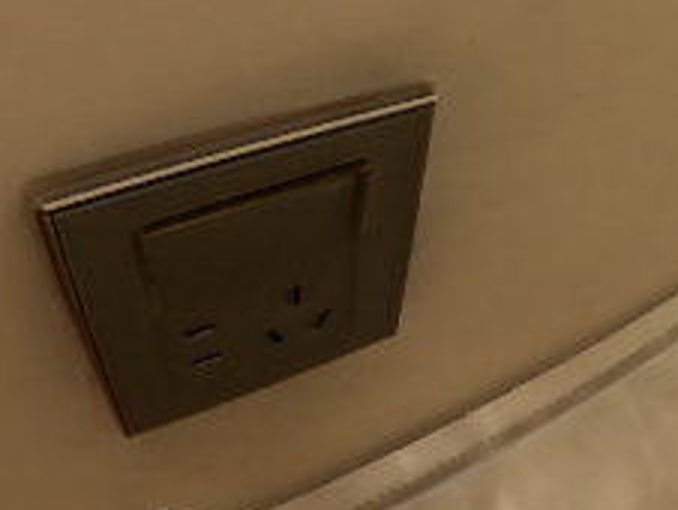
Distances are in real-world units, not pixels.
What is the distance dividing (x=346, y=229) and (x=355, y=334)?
0.05 metres

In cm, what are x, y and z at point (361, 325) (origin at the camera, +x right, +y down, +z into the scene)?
(0.6, 2.0, 20.9)

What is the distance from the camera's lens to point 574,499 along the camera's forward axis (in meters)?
0.31

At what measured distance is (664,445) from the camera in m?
0.33

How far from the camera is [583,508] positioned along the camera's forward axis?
30.8 centimetres

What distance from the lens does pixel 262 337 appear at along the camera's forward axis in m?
0.19

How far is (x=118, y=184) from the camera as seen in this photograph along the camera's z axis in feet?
0.44

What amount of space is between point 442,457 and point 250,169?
8.01 inches

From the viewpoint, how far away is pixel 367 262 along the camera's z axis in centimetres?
18.9

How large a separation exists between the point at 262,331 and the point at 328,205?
0.143ft

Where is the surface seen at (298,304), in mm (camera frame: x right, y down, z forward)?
(-10, 13, 187)

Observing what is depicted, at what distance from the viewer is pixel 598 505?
0.31m

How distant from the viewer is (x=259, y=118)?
0.479ft

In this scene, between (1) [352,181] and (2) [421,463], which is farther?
(2) [421,463]

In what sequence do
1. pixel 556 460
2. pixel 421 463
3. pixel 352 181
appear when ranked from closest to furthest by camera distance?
pixel 352 181 → pixel 421 463 → pixel 556 460

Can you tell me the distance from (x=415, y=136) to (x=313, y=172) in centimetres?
2.6

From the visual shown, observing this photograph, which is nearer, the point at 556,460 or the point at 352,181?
the point at 352,181
